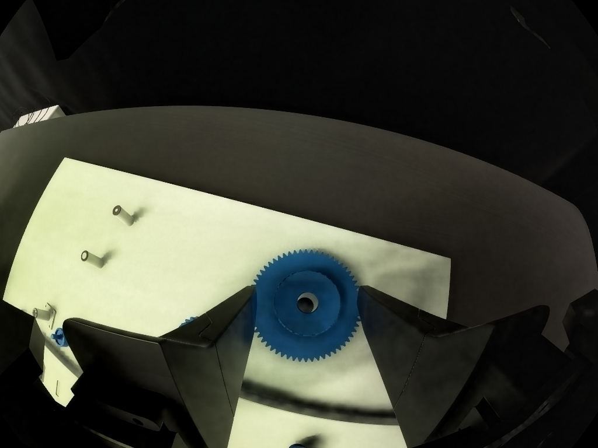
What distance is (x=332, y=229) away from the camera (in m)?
0.154

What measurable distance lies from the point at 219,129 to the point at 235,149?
0.030m

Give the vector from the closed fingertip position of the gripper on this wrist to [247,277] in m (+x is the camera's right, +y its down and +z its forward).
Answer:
(-0.034, -0.002, 0.031)

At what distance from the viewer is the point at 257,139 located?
0.191 m

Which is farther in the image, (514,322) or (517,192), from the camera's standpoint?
(517,192)

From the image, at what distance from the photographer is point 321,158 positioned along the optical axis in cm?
18.5

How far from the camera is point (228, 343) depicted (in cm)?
6.3

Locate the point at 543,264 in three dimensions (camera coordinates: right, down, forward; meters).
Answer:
(0.250, 0.041, 0.156)

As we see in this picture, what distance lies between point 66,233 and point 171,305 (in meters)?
0.129

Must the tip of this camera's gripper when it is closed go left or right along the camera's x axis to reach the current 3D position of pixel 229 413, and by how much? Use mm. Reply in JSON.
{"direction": "left", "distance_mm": 26}

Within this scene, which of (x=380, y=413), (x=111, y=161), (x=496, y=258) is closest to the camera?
(x=380, y=413)

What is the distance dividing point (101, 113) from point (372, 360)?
0.371m

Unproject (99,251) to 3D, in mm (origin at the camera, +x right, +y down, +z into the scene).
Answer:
(-148, 21, 138)

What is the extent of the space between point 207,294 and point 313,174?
112mm

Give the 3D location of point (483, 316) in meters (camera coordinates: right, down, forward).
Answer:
(0.139, 0.070, 0.137)

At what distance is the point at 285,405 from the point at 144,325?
97 mm

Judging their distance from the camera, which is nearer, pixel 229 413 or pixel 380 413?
pixel 229 413

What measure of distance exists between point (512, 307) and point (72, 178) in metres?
0.418

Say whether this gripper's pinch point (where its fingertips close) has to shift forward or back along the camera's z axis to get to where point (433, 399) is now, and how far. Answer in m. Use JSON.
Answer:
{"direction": "back", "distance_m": 0.060}

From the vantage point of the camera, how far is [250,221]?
15.4 centimetres

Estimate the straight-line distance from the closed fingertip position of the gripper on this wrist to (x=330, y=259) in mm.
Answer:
34

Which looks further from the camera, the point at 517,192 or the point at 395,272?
the point at 517,192

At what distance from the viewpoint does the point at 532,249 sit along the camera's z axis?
0.531ft

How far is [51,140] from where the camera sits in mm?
196

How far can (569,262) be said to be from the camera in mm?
157

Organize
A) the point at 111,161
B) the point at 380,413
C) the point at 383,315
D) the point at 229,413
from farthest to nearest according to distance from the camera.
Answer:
1. the point at 111,161
2. the point at 380,413
3. the point at 383,315
4. the point at 229,413

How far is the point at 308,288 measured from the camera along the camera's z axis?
0.118 metres
